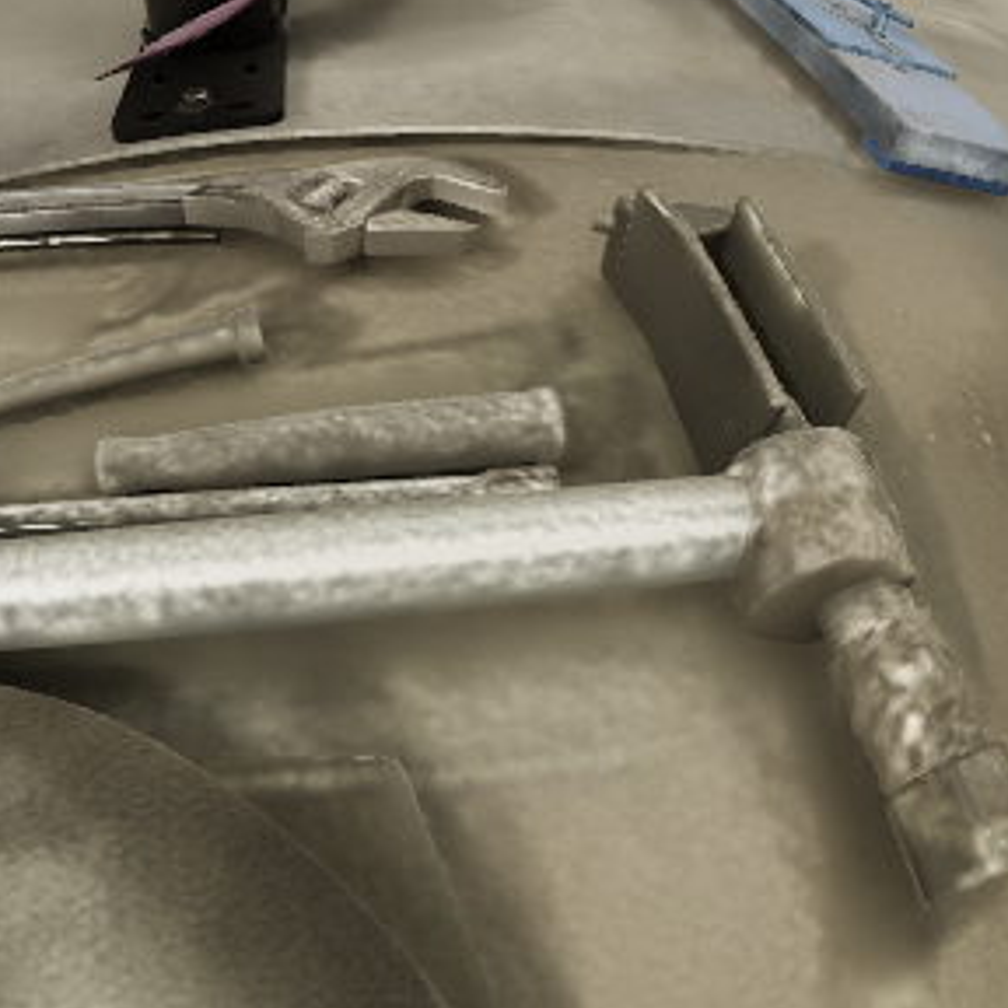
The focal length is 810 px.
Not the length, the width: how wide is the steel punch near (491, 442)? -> 16 mm.
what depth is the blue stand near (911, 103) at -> 302 mm.
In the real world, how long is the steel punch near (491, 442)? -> 110 mm.
